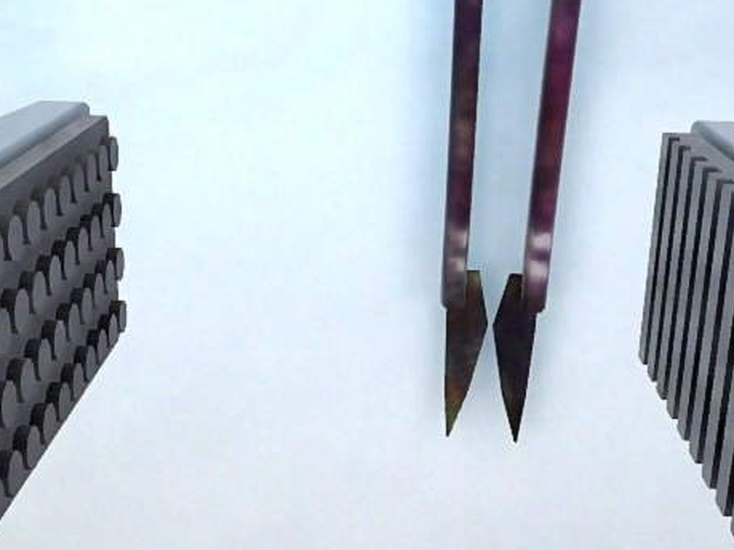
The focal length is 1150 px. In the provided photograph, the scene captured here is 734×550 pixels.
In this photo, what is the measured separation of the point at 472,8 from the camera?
19.7 centimetres

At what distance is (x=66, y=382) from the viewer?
0.296ft

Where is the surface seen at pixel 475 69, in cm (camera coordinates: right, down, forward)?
(1.9, -3.6, 20.3)

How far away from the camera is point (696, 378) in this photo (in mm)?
91

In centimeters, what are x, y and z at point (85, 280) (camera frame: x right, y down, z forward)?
(-2.4, 0.0, 9.8)

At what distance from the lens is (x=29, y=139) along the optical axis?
90 mm

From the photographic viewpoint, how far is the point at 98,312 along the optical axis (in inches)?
4.08

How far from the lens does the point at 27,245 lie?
3.28 inches

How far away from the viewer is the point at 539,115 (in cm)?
20.8

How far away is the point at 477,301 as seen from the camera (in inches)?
9.00

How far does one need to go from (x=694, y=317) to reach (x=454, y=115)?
0.395 feet

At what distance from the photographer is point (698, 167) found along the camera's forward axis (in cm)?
9.1

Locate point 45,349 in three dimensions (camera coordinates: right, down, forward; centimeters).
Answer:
(-2.4, 0.5, 8.5)

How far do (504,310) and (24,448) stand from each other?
0.157 meters
